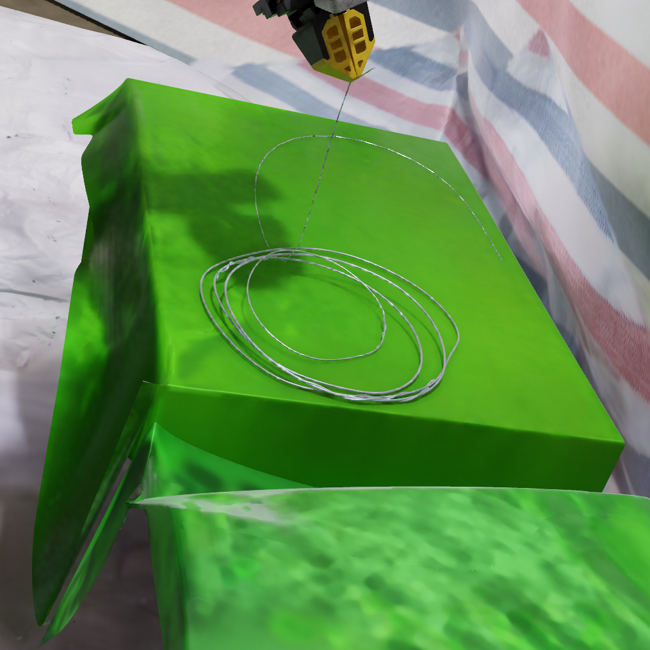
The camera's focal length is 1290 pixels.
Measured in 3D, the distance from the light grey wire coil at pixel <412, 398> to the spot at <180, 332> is 9 in.
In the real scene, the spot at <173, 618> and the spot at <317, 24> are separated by 21 in, point to point.
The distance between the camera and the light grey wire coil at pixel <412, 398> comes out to 46 in.
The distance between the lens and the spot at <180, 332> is 46 in.
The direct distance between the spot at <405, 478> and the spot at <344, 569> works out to 11 in.
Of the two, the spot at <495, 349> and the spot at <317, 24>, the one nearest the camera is the spot at <317, 24>.
